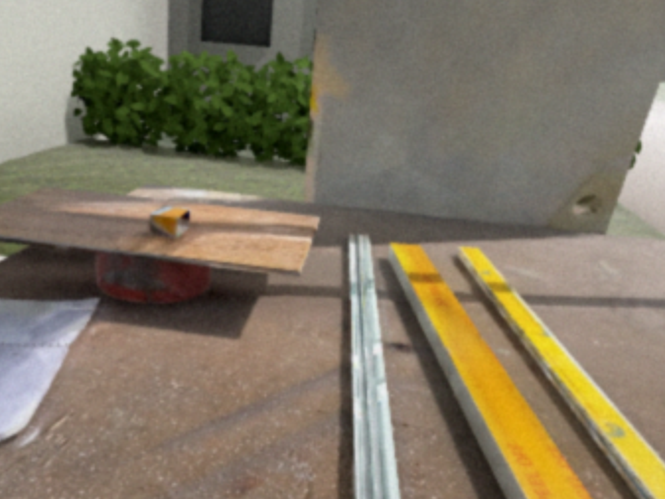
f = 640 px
Is distance camera to the wooden board near (73,213) smaller than 200 cm?
a) Yes
b) No
a)
How far is the spot at pixel (512,436) from where the picture was taken?
a) 54.0 cm
b) 36.6 cm
c) 79.6 cm
d) 117.3 cm
a)
what is distance of the spot at pixel (111,470) to the camera
a) 73.1 cm
b) 112.4 cm
c) 30.9 cm
d) 47.5 cm
d)
Distance from camera: which is greater, the spot at pixel (377,417) or the spot at pixel (600,296)?
a) the spot at pixel (600,296)
b) the spot at pixel (377,417)
a)
I'm wondering how far the wooden board near (73,213) is from the spot at pixel (600,296).
a) 124.9 cm
b) 76.1 cm
c) 46.4 cm
d) 205.0 cm
b)
